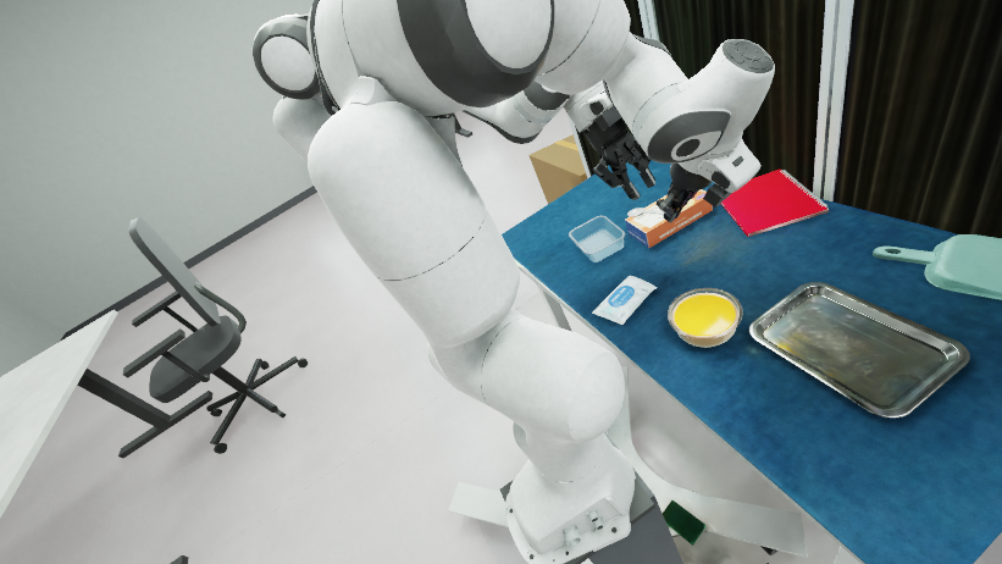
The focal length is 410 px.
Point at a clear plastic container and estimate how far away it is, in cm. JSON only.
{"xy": [601, 233], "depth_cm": 116.9}
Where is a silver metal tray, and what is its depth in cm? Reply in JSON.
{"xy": [878, 352], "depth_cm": 66.8}
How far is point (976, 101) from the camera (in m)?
0.751
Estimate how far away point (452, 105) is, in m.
0.282
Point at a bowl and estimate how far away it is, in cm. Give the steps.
Pixel: (708, 309)
Edge pixels: (682, 339), (728, 293)
Size in the image = sqrt((728 - 682)**2 + (339 - 293)**2) = 65 px
Real size ~ 12.8 cm
Distance = focal length * real size / size in the image = 410 * 12.8 / 65 = 80.7 cm
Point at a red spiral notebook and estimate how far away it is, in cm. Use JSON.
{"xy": [776, 193], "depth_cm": 100.8}
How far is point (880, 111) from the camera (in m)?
0.879
